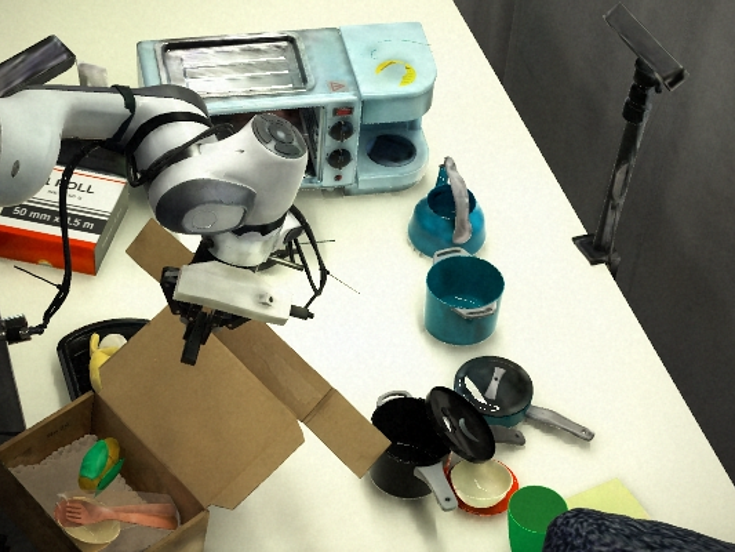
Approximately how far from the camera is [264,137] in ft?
6.248

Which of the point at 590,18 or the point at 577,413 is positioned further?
the point at 590,18

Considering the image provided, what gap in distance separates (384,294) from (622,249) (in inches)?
29.98

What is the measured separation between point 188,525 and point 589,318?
2.487 ft

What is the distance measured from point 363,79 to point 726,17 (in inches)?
22.61

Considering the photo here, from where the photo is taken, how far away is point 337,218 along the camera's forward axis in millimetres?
2738

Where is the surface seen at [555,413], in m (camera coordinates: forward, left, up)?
(2.439, -0.261, -0.191)

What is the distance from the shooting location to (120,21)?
307.0 centimetres

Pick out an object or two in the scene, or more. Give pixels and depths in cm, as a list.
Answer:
- round black cookware (477, 378): 245.6 cm
- reddish-brown utensils (79, 501): 216.1 cm
- teal pot (475, 291): 261.5 cm
- teal kettle (451, 227): 264.9 cm
- silver metal tray (215, 76): 265.3 cm
- cream dish (466, 485): 235.9 cm

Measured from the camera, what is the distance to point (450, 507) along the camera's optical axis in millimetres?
2246

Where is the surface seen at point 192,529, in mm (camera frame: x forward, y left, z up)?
(2168, 217, -313)

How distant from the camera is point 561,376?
2.527 meters

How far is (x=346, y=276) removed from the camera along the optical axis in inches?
104.17

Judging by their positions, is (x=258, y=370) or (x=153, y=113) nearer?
(x=153, y=113)

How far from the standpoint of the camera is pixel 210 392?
7.350 feet

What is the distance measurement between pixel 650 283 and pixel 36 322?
117.4cm

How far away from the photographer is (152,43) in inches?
106.02
